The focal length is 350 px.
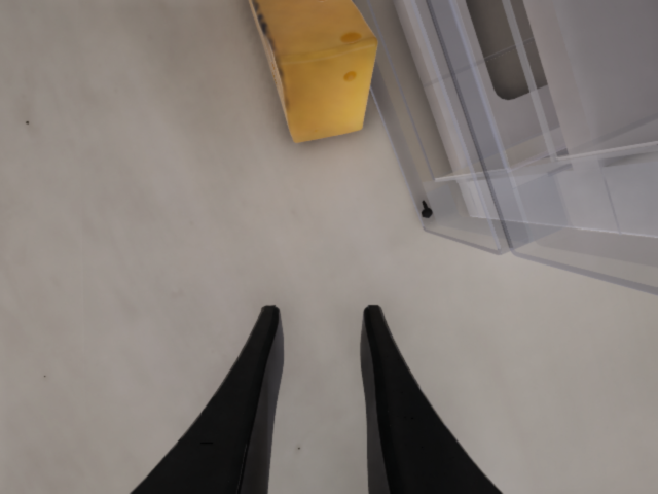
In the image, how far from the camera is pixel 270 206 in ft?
0.529

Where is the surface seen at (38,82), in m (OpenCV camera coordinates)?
(-0.125, -0.070, 0.149)

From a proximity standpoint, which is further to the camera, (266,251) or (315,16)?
(266,251)

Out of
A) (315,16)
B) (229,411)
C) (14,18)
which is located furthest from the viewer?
(14,18)

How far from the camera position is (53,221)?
0.517ft

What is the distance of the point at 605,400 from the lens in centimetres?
18.3

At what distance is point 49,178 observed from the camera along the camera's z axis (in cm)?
15.5

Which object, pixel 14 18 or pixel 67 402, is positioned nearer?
pixel 14 18

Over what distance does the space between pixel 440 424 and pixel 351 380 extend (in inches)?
3.90

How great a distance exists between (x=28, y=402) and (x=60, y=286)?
0.061 m

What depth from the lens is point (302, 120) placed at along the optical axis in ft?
0.457

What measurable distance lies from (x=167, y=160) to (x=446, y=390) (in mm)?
176

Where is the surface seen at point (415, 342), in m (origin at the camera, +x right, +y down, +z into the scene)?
(0.043, 0.048, 0.174)

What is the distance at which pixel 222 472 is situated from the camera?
71mm

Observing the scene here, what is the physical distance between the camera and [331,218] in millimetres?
163

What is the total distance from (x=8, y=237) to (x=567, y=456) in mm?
298

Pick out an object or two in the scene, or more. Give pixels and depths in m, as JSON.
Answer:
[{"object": "yellow sponge", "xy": [338, 58], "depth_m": 0.111}]

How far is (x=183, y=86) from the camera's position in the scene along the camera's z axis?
152 millimetres
